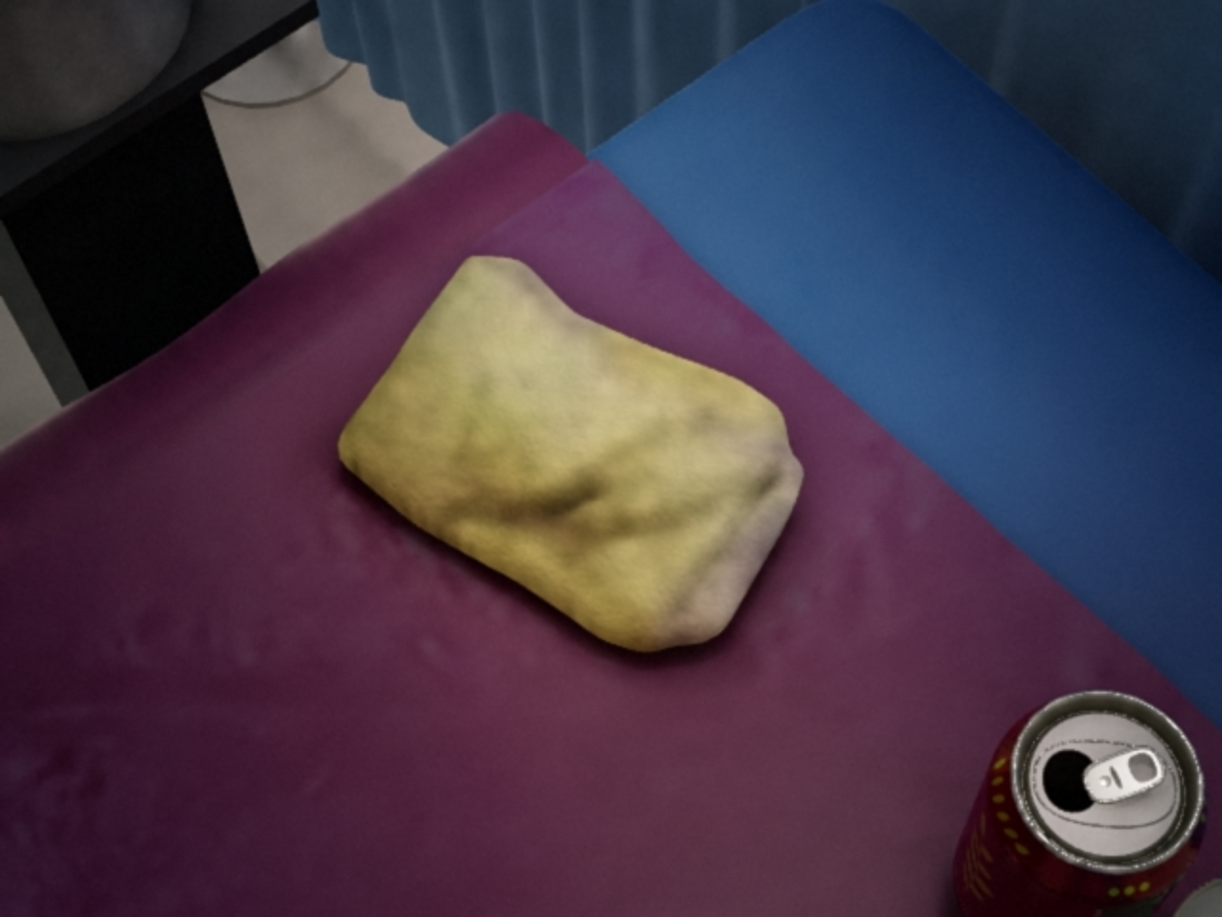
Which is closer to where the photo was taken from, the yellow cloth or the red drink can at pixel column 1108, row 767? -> Closer: the red drink can
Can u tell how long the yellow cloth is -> Maybe 0.157 m.
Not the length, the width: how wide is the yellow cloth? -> roughly 0.100 m
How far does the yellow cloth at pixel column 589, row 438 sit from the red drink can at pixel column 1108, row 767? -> Just about 0.229 m.
